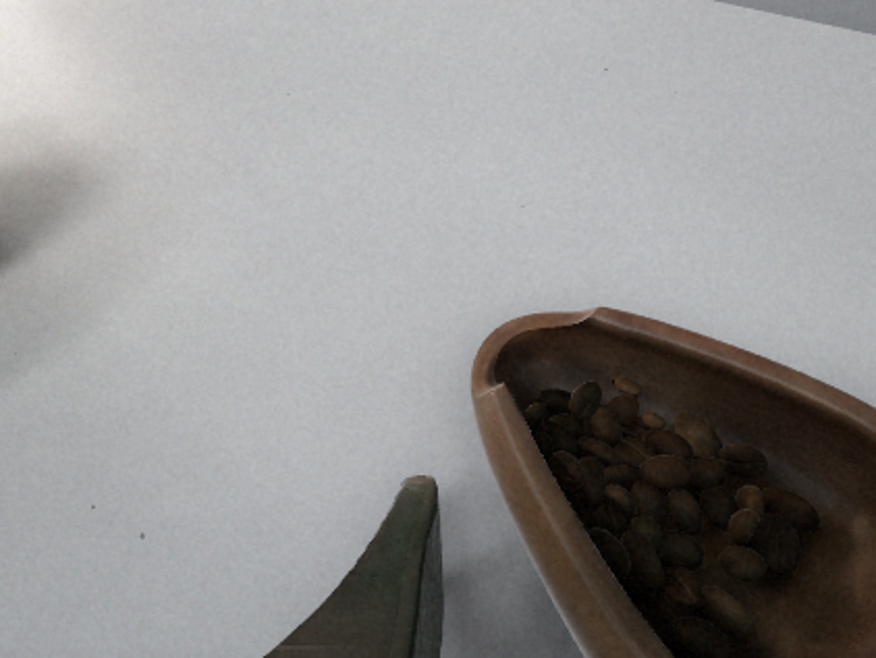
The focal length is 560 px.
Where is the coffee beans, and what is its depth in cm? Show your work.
Location: (781, 551)
Edges: (775, 574), (794, 492)
Span in pixels = √((794 - 775)² + (574 - 492)²) = 84 px
True span ≈ 1.7 cm
Distance = focal length · true span / span in pixels = 560 · 1.7 / 84 = 11.3 cm
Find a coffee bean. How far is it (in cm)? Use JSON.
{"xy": [698, 439], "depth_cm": 12.7}
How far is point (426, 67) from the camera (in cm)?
30.1
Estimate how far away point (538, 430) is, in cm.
13.2
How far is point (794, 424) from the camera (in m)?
0.122
